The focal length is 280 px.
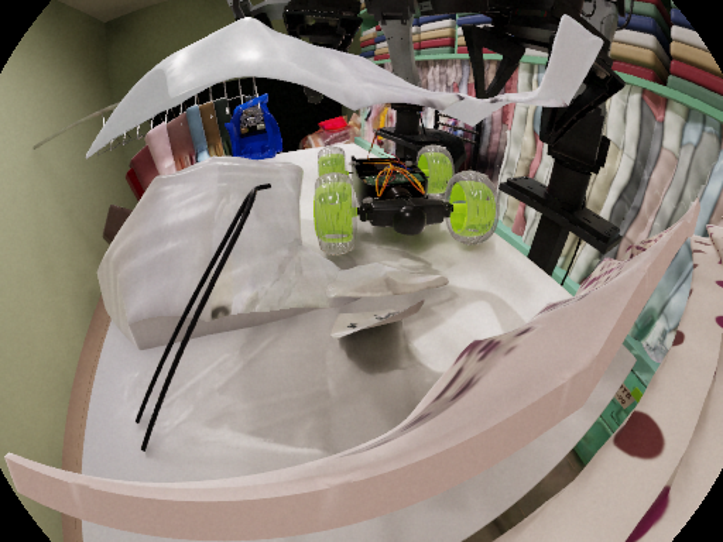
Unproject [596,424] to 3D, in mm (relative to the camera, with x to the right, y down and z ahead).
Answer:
(901, 587, 708)

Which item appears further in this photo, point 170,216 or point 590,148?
point 590,148

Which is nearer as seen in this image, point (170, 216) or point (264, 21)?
point (170, 216)

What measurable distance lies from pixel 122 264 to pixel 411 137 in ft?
2.129

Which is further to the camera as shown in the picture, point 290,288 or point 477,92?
point 477,92

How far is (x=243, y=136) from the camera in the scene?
45.7 centimetres

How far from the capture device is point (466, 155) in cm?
123.5

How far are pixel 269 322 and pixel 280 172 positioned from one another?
0.110 meters

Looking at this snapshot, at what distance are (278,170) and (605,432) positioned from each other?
4.216ft

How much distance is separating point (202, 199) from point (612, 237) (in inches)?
18.11

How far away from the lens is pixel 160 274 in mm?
154

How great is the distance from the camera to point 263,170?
0.633ft

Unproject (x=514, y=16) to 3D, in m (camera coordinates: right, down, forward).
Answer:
(0.109, -0.181, 0.122)

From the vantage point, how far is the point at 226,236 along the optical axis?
137mm

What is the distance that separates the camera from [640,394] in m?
0.534

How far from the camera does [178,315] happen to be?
6.15 inches

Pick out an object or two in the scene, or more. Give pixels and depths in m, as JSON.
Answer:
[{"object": "white paper label", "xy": [355, 319], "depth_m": 0.178}, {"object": "toy car", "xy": [432, 170], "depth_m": 0.299}, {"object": "blue shell", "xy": [254, 130], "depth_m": 0.460}]

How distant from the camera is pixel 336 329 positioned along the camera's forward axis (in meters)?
0.167
